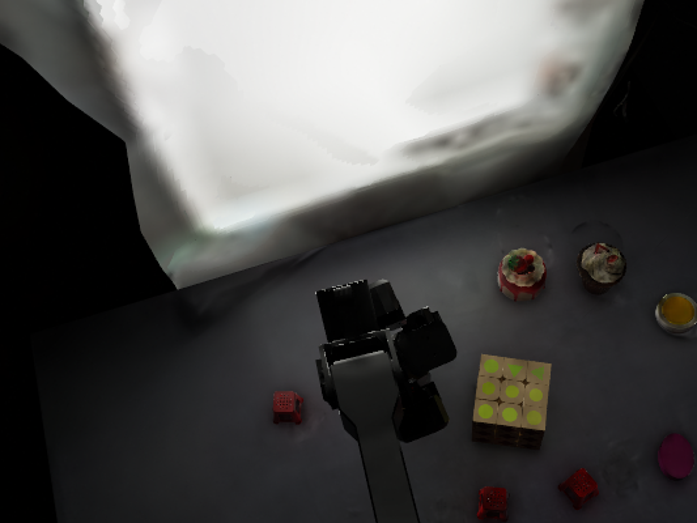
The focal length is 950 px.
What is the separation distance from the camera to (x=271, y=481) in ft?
4.056

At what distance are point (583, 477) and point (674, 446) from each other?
13.0 cm

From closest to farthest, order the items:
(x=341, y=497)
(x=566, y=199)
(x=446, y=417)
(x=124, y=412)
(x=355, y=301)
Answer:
1. (x=355, y=301)
2. (x=446, y=417)
3. (x=341, y=497)
4. (x=124, y=412)
5. (x=566, y=199)

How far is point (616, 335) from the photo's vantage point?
4.205 feet

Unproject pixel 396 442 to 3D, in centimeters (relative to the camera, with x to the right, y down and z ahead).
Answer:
(4.6, 17.0, 89.2)

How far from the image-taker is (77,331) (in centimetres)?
136.0

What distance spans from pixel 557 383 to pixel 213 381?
1.528 ft

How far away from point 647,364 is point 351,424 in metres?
0.529

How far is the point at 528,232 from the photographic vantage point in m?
1.365

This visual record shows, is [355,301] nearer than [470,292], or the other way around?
[355,301]

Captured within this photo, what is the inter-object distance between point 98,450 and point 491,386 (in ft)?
1.739

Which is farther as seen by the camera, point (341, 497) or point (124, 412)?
point (124, 412)

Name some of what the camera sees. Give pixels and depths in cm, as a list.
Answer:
- puzzle cube [523,390]: 116.8 cm
- magenta disc [675,470]: 117.9 cm
- red toy stool [300,399]: 126.9 cm
- cupcake [595,280]: 126.6 cm

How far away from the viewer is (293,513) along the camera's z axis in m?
1.215

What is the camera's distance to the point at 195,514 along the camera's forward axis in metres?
1.227

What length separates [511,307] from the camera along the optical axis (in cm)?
131.4

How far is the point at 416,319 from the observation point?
3.544 ft

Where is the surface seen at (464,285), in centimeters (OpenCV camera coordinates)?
(16.4, 3.4, 133.6)
